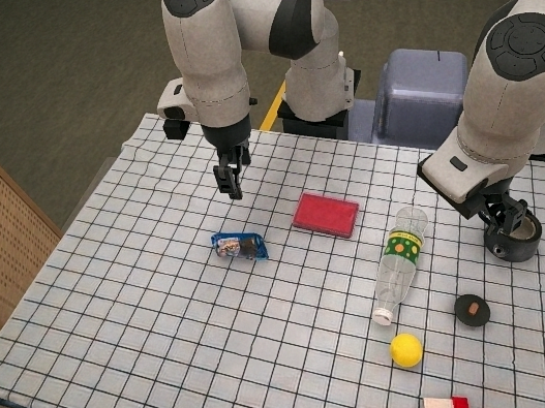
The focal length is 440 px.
Depth-wise, of the spot at pixel (484, 64) and the black lid at (474, 309), the nearer is the spot at pixel (484, 64).
The camera is separated from the red flat case at (327, 214) by 89 centimeters.
Seen from the camera, the yellow ball at (410, 348) lies at a depth of 68 centimeters.
The blue snack packet at (251, 243) lies at roughly 84 centimeters from the camera.
The distance between the lens and the spot at pixel (318, 188) is 96 centimeters.
The spot at pixel (66, 178) lies at a distance from the black lid at (474, 309) of about 194 centimeters.
Measured from the camera, the closer of the spot at pixel (66, 178) and the clear plastic bottle at (393, 281) is the clear plastic bottle at (393, 281).
